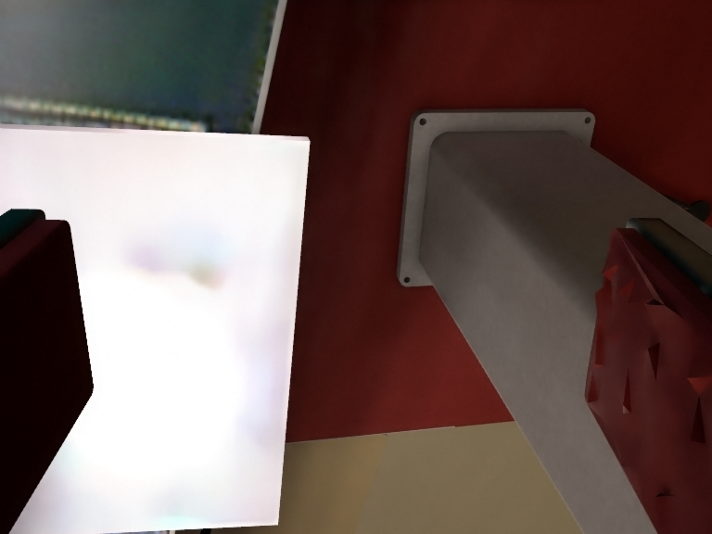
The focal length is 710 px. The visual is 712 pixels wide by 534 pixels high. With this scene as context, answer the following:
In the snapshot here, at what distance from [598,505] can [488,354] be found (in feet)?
0.531

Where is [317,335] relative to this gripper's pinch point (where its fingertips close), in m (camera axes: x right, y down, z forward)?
(-0.037, 0.065, 0.652)

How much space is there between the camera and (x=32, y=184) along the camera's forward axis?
0.198 meters

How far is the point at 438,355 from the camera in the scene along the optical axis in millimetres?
777

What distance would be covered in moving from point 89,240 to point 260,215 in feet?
0.165

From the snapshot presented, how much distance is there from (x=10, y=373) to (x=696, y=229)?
488 millimetres

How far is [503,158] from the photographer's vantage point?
58.2 centimetres

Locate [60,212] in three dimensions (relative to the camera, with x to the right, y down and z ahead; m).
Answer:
(-0.084, -0.015, 0.203)

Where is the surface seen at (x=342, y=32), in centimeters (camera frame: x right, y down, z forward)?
(-1.1, -19.5, 59.3)

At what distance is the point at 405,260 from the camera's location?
0.697 m

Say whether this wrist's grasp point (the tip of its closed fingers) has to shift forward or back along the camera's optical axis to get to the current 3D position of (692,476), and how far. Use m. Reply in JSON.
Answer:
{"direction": "back", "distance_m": 0.023}

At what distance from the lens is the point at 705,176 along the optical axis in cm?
73.7

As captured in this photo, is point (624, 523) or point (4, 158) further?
point (624, 523)

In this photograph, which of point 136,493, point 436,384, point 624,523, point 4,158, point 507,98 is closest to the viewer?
point 4,158

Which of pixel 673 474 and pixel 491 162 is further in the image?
pixel 491 162

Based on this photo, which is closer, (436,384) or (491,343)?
(491,343)

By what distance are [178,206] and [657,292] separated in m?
0.168

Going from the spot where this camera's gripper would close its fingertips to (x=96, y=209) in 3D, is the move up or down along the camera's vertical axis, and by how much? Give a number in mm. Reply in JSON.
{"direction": "up", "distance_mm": 21}

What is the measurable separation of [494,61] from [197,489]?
49.0 centimetres

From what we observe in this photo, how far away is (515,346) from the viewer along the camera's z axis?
0.485 meters

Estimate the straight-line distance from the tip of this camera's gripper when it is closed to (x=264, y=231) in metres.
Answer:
0.143

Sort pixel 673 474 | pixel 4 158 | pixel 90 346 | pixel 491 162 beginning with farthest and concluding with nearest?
pixel 491 162
pixel 90 346
pixel 4 158
pixel 673 474

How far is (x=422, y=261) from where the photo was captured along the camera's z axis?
0.686 metres

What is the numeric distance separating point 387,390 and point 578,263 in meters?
0.401

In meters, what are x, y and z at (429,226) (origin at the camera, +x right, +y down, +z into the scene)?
(0.068, -0.037, 0.658)

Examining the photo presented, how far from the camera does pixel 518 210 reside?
49.2cm

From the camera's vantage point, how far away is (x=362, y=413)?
793 millimetres
